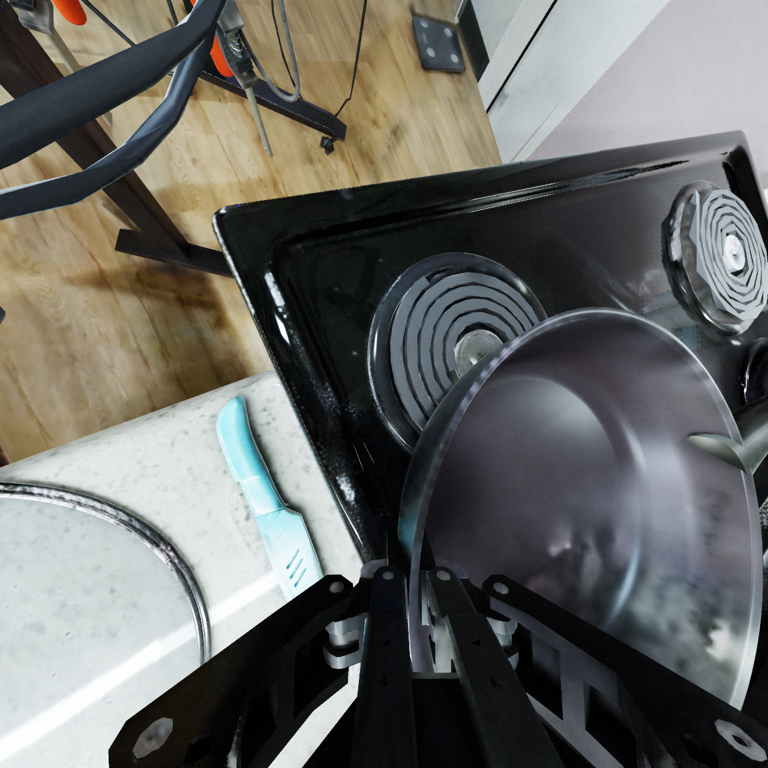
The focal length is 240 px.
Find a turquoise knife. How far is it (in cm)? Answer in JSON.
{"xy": [234, 441], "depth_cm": 17.8}
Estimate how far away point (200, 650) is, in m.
0.169
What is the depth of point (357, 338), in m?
0.175
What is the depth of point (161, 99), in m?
0.935
